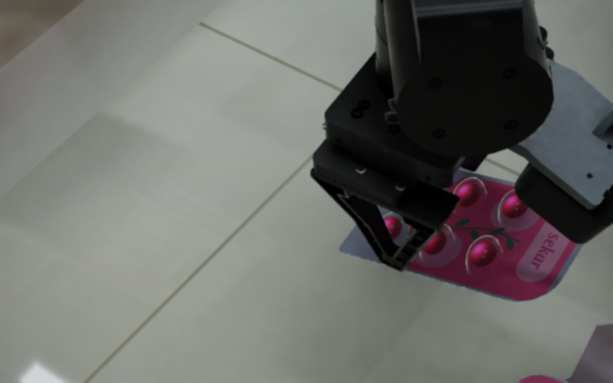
The camera is separated from the spot at column 417, row 136 by 46.8 cm.
The spot at column 532, row 153 sits 53.8 cm from the camera.
The distance between the lens and the spot at column 563, row 73 is 56.5 cm.
Of the spot at column 381, row 166 and the spot at column 461, row 67, the one in front from the camera's view is the spot at column 461, row 67.
Measured in 3D, the distance from the spot at column 452, row 144 to the spot at column 381, row 166 is 9.5 cm.
